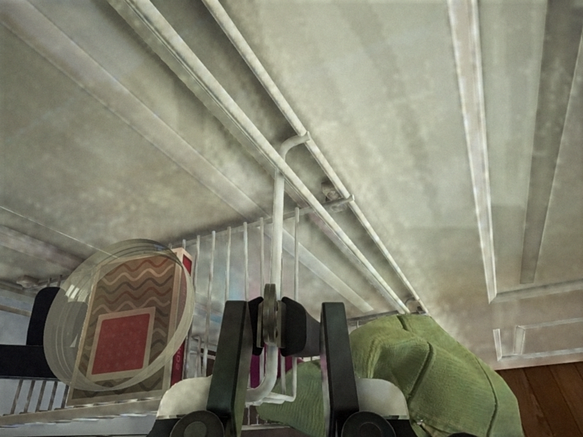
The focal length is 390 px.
Operator: Relative to the camera, is point (x=581, y=103) nearer than the clear container seen at (x=67, y=328)?
Robot: yep
Operator: Which is farther away in this picture, point (x=371, y=408) or point (x=86, y=145)?
Robot: point (x=86, y=145)
Operator: Given point (x=488, y=89) and point (x=474, y=178), return the one farther from the camera.
Robot: point (x=474, y=178)
Operator: Checking: how far is point (x=545, y=93) from my camera right now (centimetres)?
Robot: 19.0 cm
Operator: What depth does the camera see point (x=480, y=96) at (centimetres)?
Robot: 18.8 cm
Operator: Report the point-to-point distance between point (x=86, y=145) and the clear container seen at (x=67, y=328). Report lengths in centimetres.
Robot: 12.4 cm
